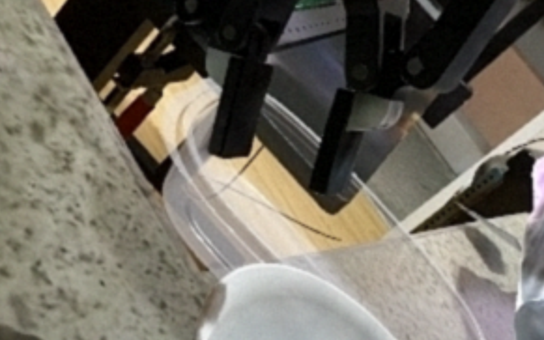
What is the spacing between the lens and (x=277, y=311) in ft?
0.97

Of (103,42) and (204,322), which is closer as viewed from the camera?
(204,322)

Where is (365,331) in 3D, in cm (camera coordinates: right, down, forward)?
(4.2, 7.2, 31.3)

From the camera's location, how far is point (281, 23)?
269 mm

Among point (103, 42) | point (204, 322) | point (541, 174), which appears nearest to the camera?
point (204, 322)

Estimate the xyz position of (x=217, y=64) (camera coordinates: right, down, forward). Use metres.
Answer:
(-0.020, -0.039, 0.264)

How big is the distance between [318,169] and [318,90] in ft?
1.59

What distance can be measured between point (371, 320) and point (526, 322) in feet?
0.82

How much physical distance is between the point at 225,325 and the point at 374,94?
0.11 m

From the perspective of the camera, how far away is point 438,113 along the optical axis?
46.50 inches

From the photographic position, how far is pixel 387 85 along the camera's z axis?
0.766ft

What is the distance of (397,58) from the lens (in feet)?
0.76

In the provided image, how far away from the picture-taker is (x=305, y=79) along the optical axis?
0.71 m

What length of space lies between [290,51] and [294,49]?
0.049ft

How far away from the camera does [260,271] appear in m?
0.28

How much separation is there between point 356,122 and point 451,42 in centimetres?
4.2

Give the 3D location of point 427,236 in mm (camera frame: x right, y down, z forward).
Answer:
(143, 61, 648)

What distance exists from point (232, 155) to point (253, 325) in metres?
0.07

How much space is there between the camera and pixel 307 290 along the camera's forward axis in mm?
300

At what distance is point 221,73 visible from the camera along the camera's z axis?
0.26 meters

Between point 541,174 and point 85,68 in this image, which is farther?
point 85,68

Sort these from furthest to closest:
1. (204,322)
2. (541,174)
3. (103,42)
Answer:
(103,42) → (541,174) → (204,322)

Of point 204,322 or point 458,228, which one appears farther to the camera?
point 458,228
